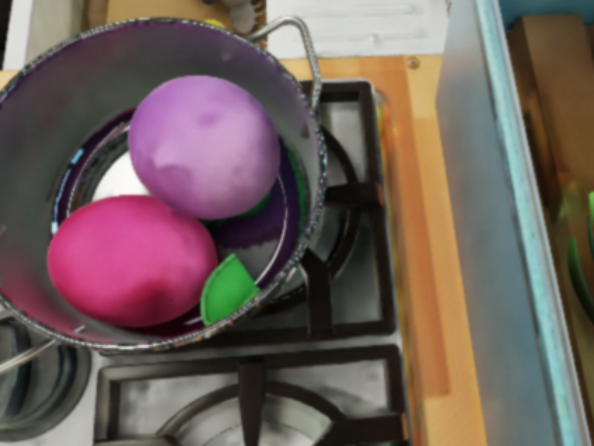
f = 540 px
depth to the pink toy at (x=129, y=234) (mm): 219
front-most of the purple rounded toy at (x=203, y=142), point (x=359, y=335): purple rounded toy at (x=203, y=142)
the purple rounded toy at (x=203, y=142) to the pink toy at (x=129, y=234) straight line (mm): 48
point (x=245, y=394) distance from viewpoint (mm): 242
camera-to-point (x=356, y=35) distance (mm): 332
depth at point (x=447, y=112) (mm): 228
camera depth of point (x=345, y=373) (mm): 262
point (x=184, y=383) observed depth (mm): 264
